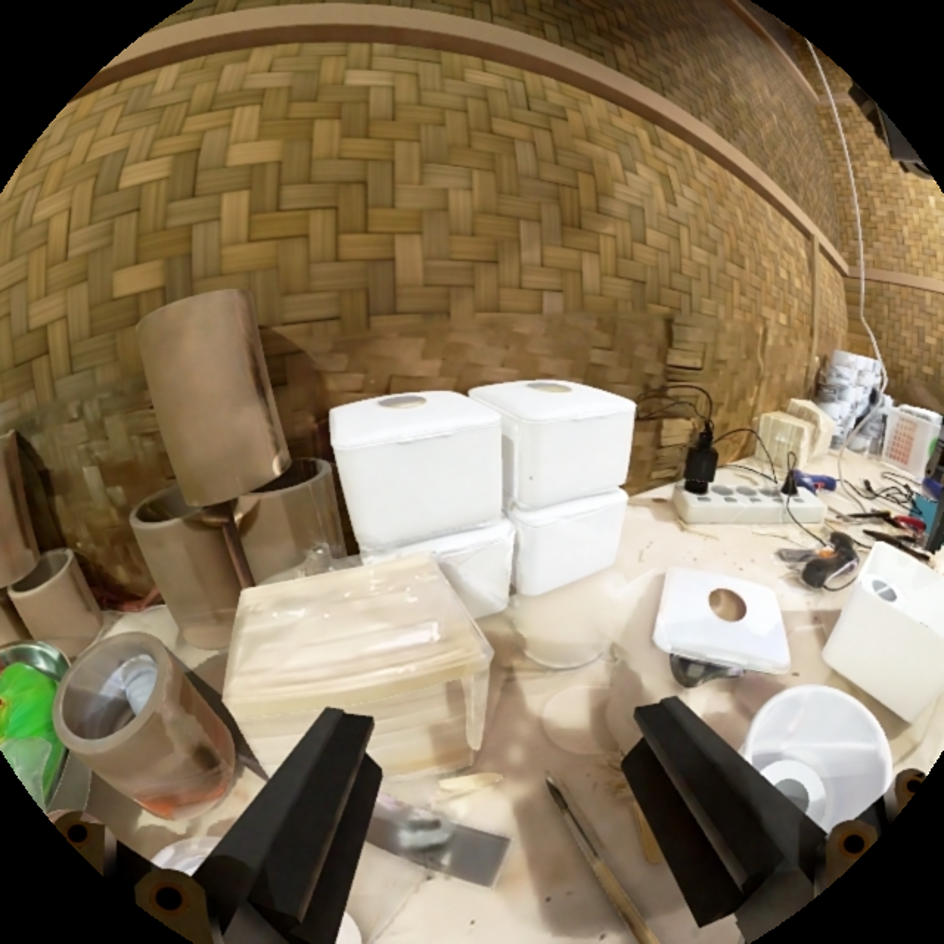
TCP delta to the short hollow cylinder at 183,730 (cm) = left 15.6, down 6.6 and forward 3.9
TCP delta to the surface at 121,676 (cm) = left 23.3, down 6.5 and forward 6.0
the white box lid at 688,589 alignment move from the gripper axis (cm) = right 18.1 and down 3.9
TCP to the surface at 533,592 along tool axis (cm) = 23.9
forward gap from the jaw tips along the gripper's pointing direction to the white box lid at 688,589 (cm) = 20.2
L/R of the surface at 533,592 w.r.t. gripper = right
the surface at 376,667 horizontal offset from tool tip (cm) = left 4.9
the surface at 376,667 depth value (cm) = 14.4
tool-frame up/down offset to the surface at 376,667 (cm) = down 1.8
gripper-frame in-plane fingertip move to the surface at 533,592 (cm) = right 4.6 and down 4.3
